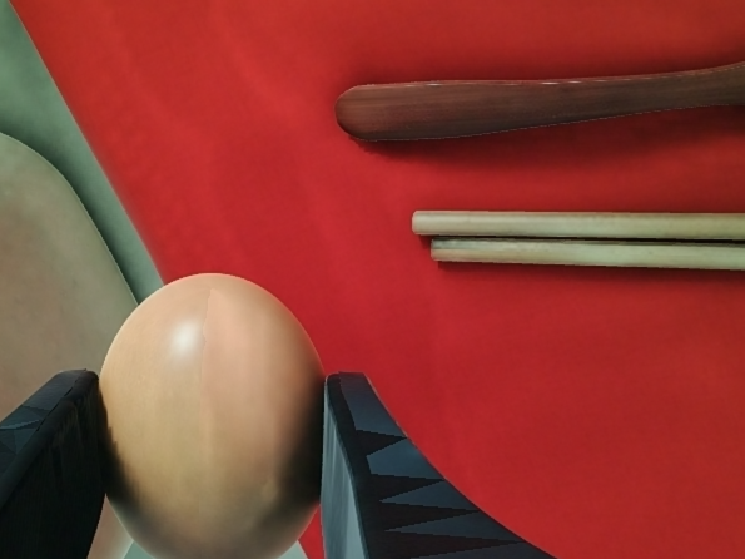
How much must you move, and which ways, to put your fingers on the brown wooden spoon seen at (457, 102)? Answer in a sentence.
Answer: Getting the fingertips onto the brown wooden spoon seen at (457, 102) requires moving 5.5cm to the right, 3.1cm up and 9.9cm forward.
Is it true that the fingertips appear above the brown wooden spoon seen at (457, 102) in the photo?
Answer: No.
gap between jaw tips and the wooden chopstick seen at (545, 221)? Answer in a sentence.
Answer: The Euclidean distance from the gripper fingertips to the wooden chopstick seen at (545, 221) is 12.8cm.
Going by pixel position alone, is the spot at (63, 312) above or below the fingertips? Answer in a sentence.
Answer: In the shot, the spot at (63, 312) is above the fingertips.
